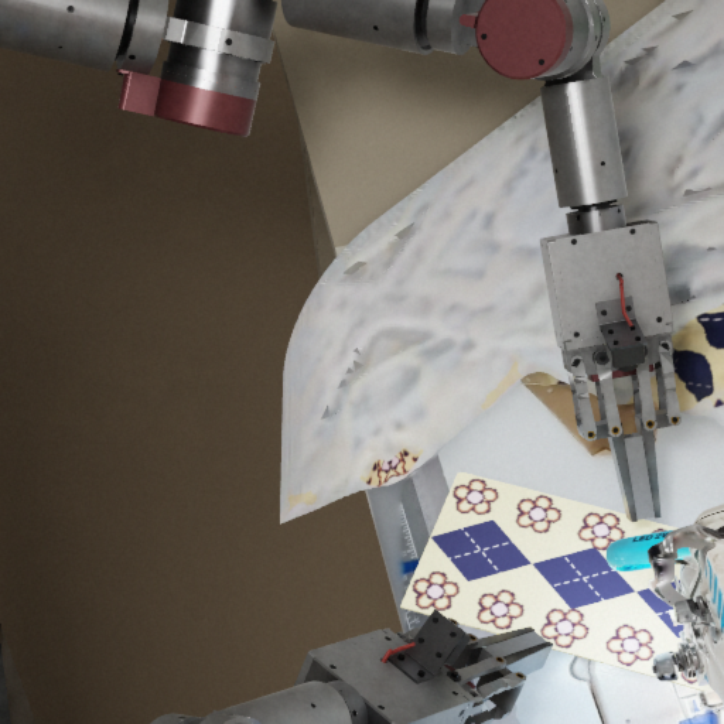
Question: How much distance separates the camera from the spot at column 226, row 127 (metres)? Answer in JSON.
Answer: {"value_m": 1.66}

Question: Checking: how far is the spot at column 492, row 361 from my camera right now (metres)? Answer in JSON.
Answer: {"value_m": 1.77}

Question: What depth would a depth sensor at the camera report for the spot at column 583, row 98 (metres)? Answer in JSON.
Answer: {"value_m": 1.60}

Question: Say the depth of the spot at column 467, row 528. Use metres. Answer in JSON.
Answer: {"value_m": 1.70}

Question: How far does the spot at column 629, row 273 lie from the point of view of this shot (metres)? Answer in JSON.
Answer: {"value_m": 1.62}

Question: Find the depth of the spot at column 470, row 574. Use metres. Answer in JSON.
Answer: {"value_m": 1.68}

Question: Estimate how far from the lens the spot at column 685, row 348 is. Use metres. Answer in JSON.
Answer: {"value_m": 1.77}

